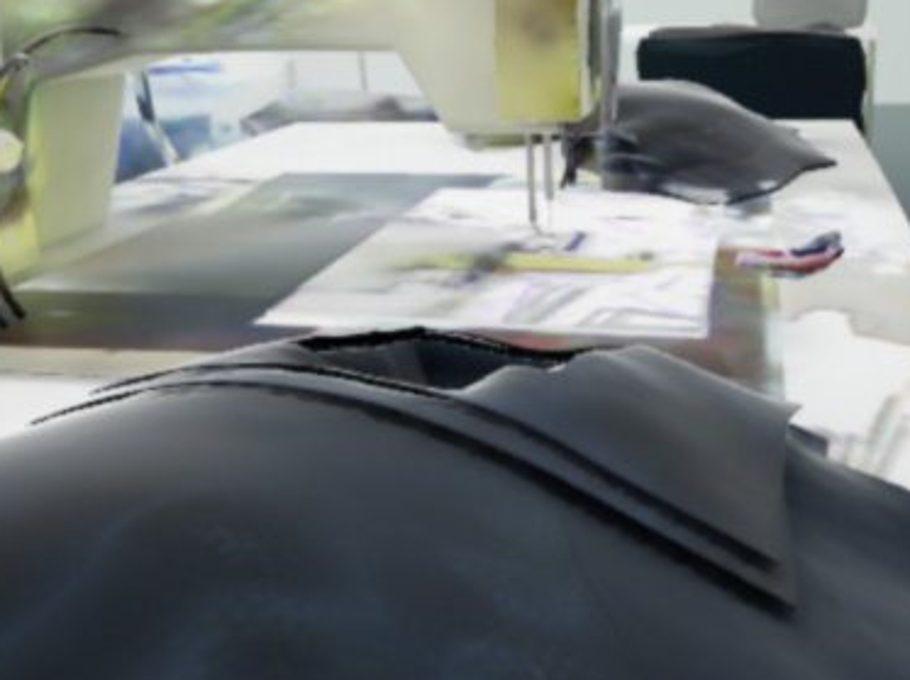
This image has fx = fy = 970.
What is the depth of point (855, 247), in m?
0.87
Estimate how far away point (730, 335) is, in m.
0.68
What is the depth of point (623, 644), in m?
0.23
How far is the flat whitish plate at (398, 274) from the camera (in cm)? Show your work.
Actual size ≈ 33.3 cm
Opposite edges: (351, 249), (712, 267)
Size in pixels = √((712 − 351)² + (267 − 249)²) = 361 px
Distance from the camera = focal length × actual size / size in pixels = 970 × 33.3 / 361 = 89.5 cm
